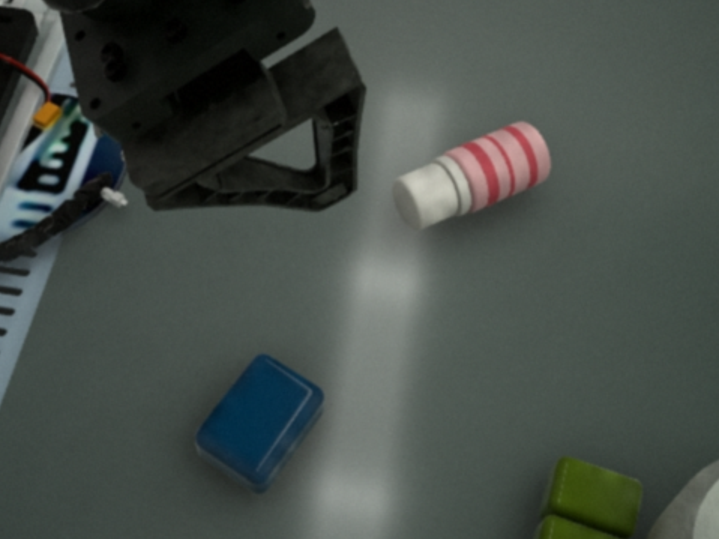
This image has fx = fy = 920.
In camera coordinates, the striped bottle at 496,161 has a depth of 17 inches.
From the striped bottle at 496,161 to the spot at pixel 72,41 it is 9 inches.
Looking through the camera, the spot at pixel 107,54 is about 9 inches away.
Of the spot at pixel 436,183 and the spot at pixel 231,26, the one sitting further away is the spot at pixel 436,183.
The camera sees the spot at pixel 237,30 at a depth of 9 inches.
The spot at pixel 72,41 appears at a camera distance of 10 inches.
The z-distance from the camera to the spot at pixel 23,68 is 19 inches.
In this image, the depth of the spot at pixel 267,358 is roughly 15 inches.
